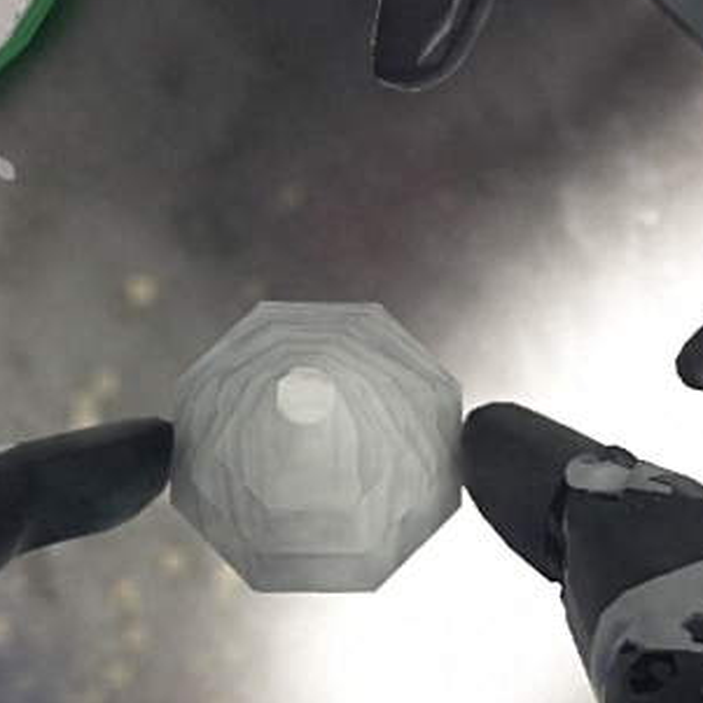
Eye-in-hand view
Find the distance between the cone brush near column 288, row 468 and the camera. Use cm. Number only. 12
camera to the spot at column 202, row 113 distance pls
Use cm. Number only. 27
distance from camera to the spot at column 444, row 40 (cm)? Number only. 17
Looking at this photo, what's the depth of the spot at column 15, row 297 (cm)? Number only. 27
The spot at column 232, row 472 further away than the spot at column 622, row 57? Return a boolean. False
How far from the camera would you say the spot at column 3, row 463 is (cm)? Number only. 13
Estimate the camera's range to the spot at column 29, row 134. Use cm. Number only. 27
What's the as-the-crow-flies distance from the spot at column 202, row 113 to the cone brush near column 288, row 468 (cm)? Number only. 15
